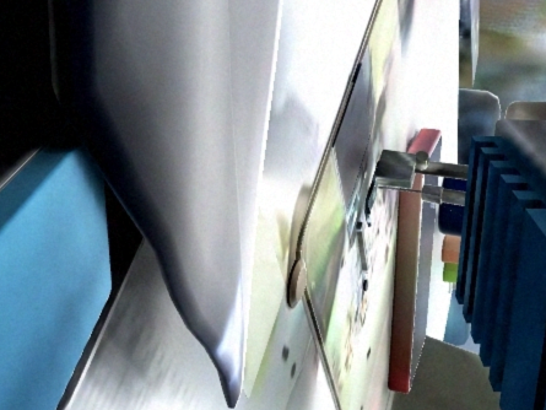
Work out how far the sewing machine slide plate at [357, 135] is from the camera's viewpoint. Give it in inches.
12.9
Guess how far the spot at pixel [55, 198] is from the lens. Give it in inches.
2.6
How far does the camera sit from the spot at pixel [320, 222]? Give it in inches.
11.4
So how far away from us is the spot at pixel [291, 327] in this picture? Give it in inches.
10.8
